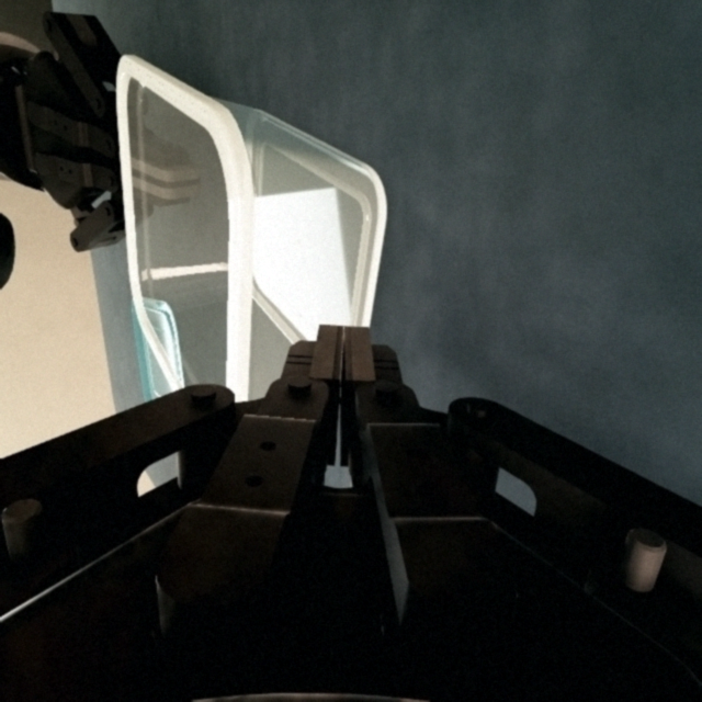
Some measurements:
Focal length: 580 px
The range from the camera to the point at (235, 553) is 6 cm.
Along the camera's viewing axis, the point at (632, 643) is 7 cm out.
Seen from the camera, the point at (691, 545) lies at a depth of 8 cm.
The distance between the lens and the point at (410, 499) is 8 cm.
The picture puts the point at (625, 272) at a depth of 11 cm.
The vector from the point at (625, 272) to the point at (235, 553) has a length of 9 cm.
